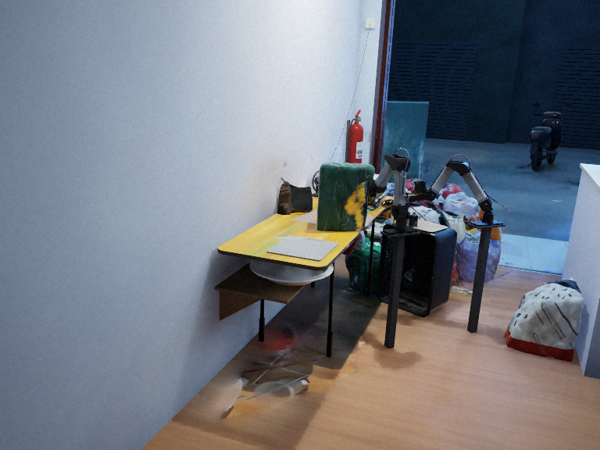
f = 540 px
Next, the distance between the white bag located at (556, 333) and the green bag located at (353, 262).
1.41 meters
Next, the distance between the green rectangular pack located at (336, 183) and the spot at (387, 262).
1.17 meters
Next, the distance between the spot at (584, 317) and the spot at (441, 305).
0.90 meters
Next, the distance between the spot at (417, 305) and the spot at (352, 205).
1.19 meters
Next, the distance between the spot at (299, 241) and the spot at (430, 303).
1.28 meters
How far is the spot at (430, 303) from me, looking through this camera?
3.58 meters
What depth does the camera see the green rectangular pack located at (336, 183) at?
2.88 meters
